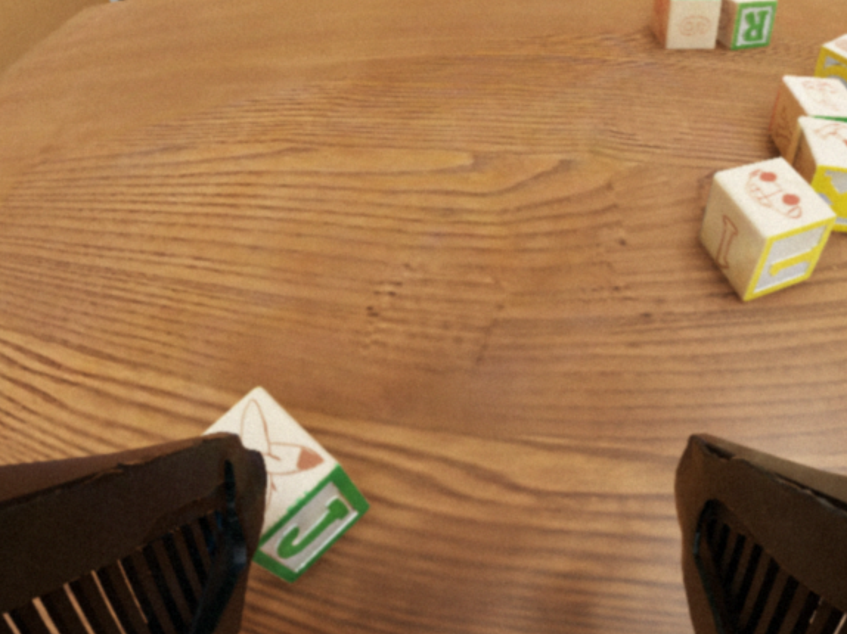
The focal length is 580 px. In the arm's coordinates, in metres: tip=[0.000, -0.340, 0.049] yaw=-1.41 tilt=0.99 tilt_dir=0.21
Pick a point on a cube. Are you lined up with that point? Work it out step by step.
Cube: at (776, 218)
Going straight down, the gripper lands at: (487, 551)
Offset right in the image ~ 0.086 m
Offset up in the image ~ 0.078 m
Image right, in the arm's axes = (cos(yaw), sin(yaw)) = (cos(-1.41), sin(-1.41)) = (0.160, -0.987)
Image up, in the arm's axes = (-sin(yaw), cos(yaw)) = (0.987, 0.160)
Move = offset right * image right + offset up * image up = 0.086 * (0.160, -0.987) + 0.078 * (0.987, 0.160) = (0.091, -0.072) m
New position = tip + move = (0.000, -0.340) + (0.091, -0.072) = (0.091, -0.412) m
Distance to move = sqrt(0.091**2 + (-0.072)**2) = 0.116 m
Lined up (within 0.02 m)? 0.116 >= 0.02, so no
